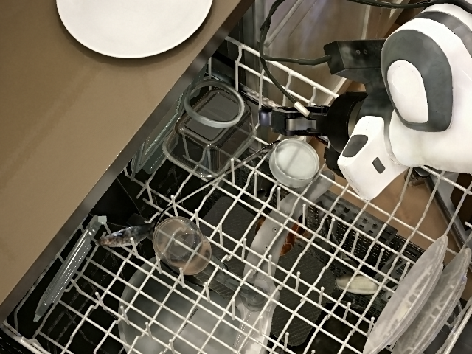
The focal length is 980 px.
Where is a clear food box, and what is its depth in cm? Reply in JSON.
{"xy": [186, 135], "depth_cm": 142.8}
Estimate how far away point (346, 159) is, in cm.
107.6
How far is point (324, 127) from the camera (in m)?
1.151
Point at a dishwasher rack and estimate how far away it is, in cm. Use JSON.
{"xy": [265, 246], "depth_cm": 148.1}
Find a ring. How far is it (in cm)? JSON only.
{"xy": [234, 93], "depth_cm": 148.3}
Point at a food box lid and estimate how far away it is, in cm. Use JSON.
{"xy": [41, 309], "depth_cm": 129.7}
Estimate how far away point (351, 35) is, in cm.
192.6
